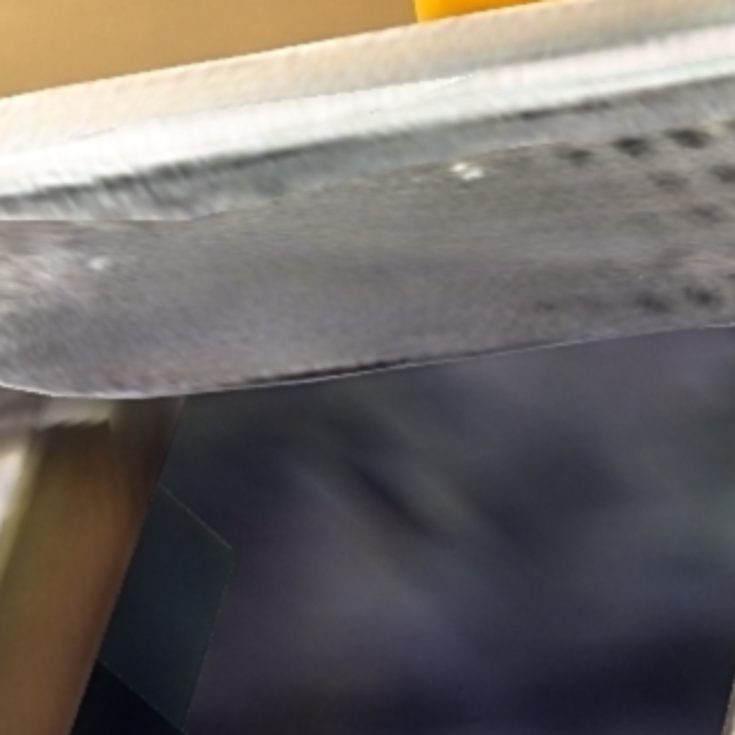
The point at column 209, row 488 lies at roughly 6.0ft from the camera.
The point at column 244, row 427 lies at a distance from the point at column 694, row 664 of about 0.8ft.
Between the point at column 578, row 358 and the point at column 546, row 307, the one more in the foreground is the point at column 546, row 307.
